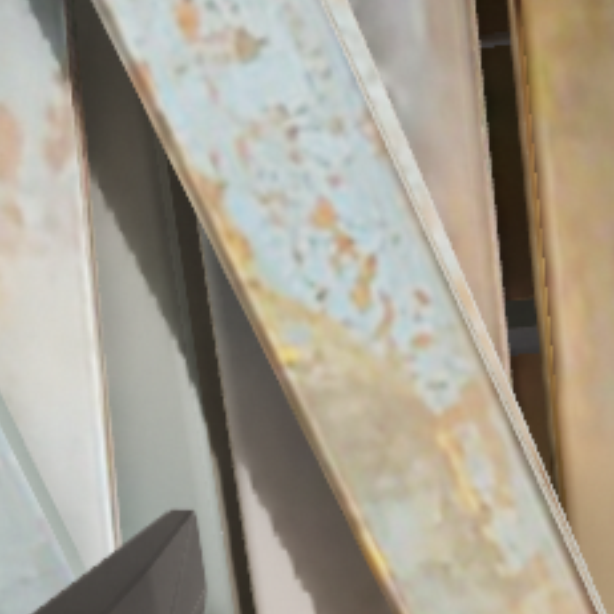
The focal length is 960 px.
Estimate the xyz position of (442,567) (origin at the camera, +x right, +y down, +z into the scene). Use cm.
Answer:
(3.0, 5.8, 21.2)

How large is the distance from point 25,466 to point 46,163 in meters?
0.072

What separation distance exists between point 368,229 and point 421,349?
1.10 inches

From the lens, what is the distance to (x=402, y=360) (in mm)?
205

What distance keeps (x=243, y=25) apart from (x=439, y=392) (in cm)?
8.6

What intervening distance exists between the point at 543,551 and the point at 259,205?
9.8cm

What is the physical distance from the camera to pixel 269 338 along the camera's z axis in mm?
208

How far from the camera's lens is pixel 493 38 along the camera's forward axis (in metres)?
0.255

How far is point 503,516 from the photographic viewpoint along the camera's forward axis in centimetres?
20.8

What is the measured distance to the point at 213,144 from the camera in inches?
7.98

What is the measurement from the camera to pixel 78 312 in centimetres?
23.7

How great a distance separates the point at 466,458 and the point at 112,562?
12.1 cm

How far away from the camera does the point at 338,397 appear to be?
0.208 metres

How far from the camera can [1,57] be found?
22.9 centimetres

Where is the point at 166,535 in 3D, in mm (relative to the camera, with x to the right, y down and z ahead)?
(-15, 24, 105)

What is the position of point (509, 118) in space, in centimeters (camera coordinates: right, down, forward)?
(5.5, -5.1, 25.5)

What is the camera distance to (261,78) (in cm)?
19.9
